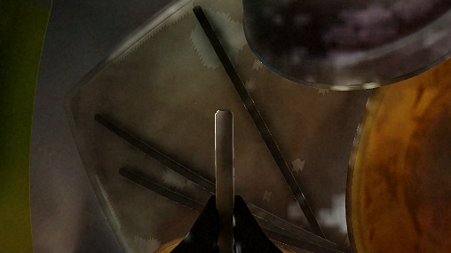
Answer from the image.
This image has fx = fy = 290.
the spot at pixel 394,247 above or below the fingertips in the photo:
below
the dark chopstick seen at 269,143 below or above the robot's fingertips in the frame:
above
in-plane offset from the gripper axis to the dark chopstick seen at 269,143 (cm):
3.1 to the right, then 3.1 down
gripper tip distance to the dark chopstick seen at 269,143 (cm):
10.5
